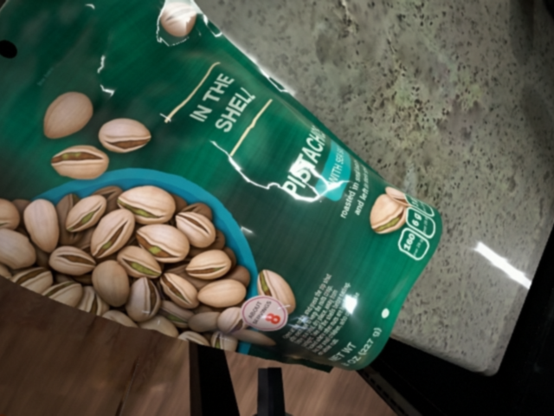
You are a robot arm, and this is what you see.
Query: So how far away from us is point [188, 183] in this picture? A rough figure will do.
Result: 8 centimetres
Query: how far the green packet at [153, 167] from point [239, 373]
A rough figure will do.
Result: 127 centimetres
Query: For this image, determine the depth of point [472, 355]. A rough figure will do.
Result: 22 centimetres
